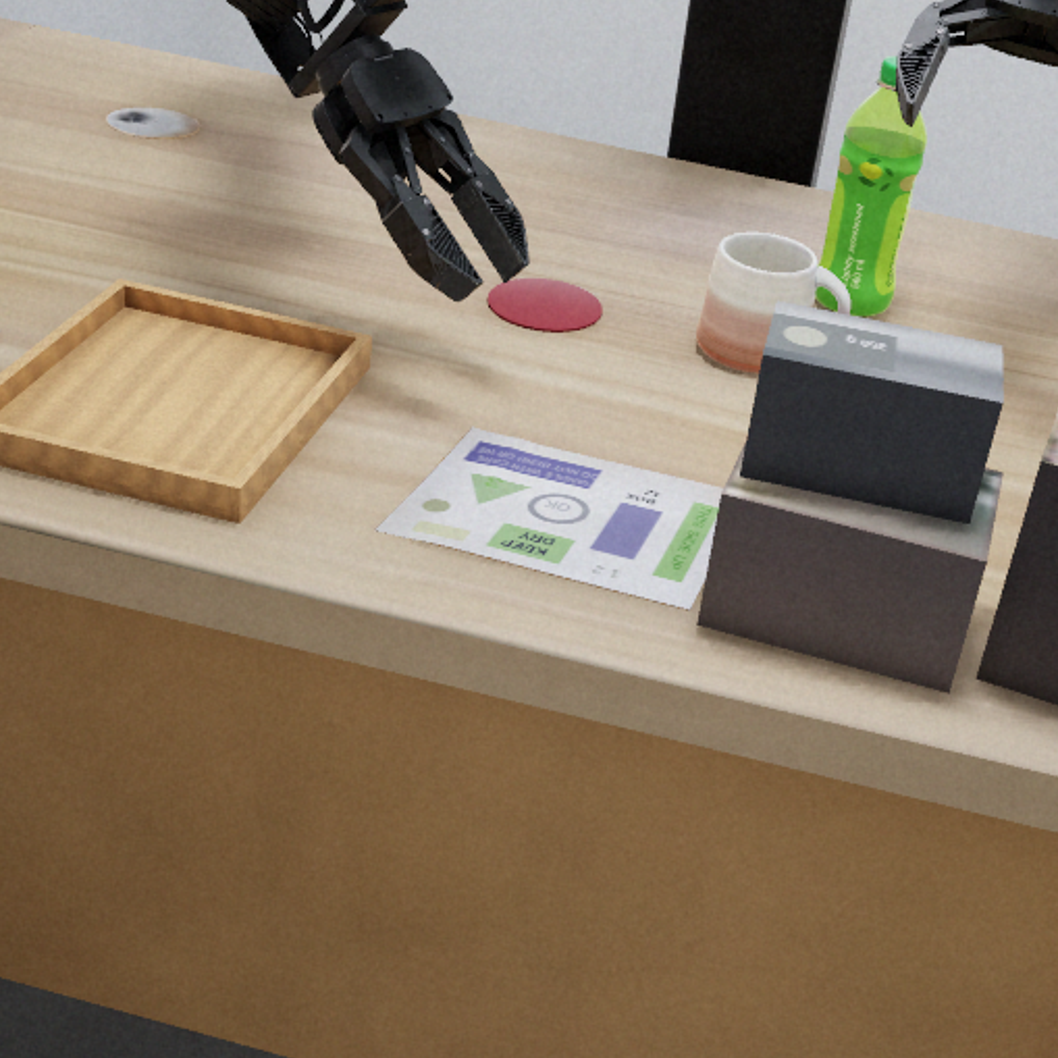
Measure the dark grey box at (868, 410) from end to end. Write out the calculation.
Physical size ≈ 13.1 cm
Endpoints: (756, 388), (993, 436)
Size in pixels = √((993 - 756)² + (436 - 388)²) = 242 px
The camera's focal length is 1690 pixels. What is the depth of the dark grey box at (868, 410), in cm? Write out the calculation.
Distance = focal length × physical size / size in pixels = 1690 × 13.1 / 242 = 91.5 cm
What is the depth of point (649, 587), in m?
1.011
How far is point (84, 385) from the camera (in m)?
1.108
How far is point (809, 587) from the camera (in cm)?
95.5
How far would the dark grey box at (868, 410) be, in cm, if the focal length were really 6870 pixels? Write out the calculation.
Distance = focal length × physical size / size in pixels = 6870 × 13.1 / 242 = 371.9 cm
